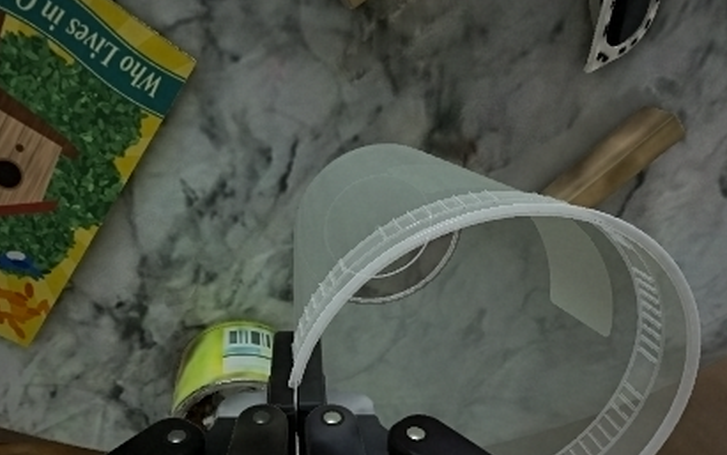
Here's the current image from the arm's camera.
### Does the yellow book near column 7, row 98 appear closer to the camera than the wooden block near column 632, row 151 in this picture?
Yes

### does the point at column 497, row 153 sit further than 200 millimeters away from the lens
Yes

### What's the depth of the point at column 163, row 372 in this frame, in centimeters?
34.0 centimeters

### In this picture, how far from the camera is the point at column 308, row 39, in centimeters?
28.7 centimeters

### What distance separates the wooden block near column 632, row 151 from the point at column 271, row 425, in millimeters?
275 millimeters

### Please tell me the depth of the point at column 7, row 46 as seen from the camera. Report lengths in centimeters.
25.0 centimeters

